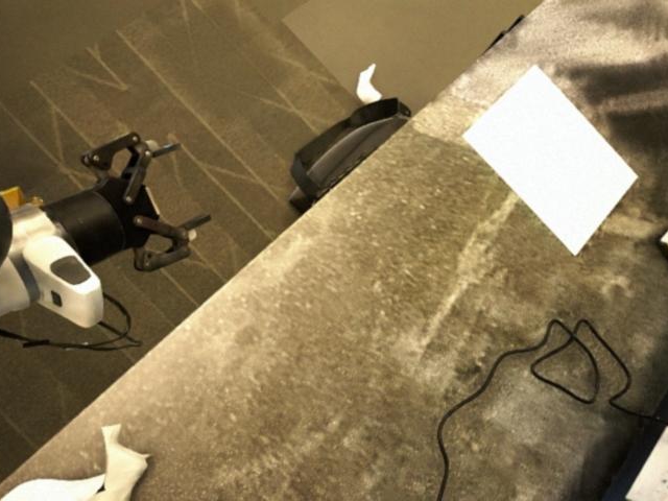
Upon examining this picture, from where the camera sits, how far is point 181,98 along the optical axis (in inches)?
63.62

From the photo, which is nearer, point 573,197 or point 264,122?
point 573,197

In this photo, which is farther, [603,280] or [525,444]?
[603,280]

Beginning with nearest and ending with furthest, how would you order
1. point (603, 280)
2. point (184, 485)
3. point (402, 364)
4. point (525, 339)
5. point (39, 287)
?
point (39, 287), point (184, 485), point (402, 364), point (525, 339), point (603, 280)

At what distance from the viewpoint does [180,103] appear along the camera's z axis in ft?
5.287

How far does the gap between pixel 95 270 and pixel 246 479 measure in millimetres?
1034

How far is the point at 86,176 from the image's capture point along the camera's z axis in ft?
4.917

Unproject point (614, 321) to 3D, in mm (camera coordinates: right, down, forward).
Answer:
(473, 121, 795)

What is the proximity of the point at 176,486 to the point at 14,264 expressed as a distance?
0.336 metres

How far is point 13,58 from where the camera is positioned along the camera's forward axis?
1524 millimetres

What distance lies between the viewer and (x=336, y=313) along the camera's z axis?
0.696 m

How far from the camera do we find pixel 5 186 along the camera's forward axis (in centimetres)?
144.5

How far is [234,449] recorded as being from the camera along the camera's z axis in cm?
62.9

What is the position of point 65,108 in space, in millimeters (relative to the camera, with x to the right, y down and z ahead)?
(-817, -434, 1528)

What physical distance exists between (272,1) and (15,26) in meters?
0.817

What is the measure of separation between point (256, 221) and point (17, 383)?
0.783 m

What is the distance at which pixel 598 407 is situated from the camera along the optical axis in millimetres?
755
